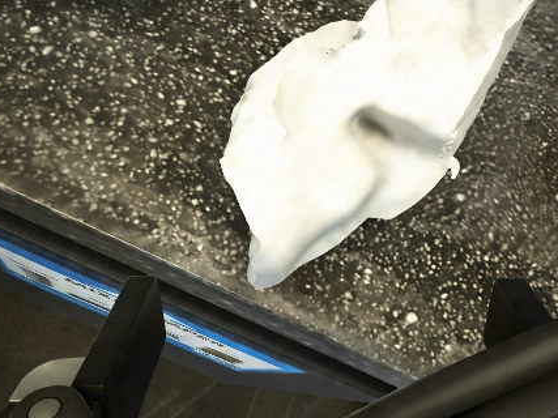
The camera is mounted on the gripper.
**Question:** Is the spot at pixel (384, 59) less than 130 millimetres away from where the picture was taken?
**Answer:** No.

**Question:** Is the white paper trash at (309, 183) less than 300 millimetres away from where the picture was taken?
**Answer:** Yes.

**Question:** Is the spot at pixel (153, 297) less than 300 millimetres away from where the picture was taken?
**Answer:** Yes.

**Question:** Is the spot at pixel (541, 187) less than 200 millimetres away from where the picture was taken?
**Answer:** No.

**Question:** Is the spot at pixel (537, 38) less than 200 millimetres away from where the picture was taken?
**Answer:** No.

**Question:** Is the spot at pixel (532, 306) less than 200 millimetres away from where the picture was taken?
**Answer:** Yes.

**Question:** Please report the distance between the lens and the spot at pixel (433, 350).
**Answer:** 230 millimetres.

